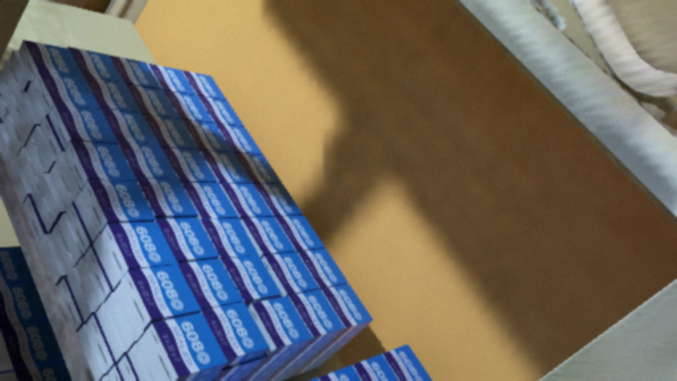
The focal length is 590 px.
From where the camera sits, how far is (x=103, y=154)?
535mm

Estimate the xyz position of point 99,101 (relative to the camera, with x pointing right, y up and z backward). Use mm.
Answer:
(-236, 88, -587)

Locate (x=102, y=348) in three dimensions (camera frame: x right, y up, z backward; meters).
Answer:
(-0.187, -0.125, -0.470)

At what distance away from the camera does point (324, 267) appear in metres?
0.620

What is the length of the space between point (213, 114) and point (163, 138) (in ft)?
0.349

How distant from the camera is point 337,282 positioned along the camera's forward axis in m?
0.617

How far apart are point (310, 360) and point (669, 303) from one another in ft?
1.400

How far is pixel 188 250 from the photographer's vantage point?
20.25 inches

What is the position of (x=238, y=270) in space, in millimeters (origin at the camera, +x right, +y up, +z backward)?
(-90, -72, -536)

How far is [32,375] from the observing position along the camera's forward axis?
0.694m

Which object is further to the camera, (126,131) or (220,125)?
(220,125)

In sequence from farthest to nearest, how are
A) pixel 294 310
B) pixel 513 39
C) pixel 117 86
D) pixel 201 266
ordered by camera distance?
1. pixel 117 86
2. pixel 294 310
3. pixel 201 266
4. pixel 513 39

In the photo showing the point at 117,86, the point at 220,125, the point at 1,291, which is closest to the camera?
the point at 117,86

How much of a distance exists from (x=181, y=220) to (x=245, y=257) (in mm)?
68

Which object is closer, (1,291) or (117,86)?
(117,86)

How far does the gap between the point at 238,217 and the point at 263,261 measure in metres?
0.055

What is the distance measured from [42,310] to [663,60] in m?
0.759

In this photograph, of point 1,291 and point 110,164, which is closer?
point 110,164

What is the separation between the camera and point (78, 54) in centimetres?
62.0

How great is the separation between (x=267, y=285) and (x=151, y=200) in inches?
5.10

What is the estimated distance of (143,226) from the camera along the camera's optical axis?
501 mm

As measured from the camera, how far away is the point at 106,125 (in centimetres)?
56.7

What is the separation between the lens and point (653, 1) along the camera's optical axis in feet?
0.780
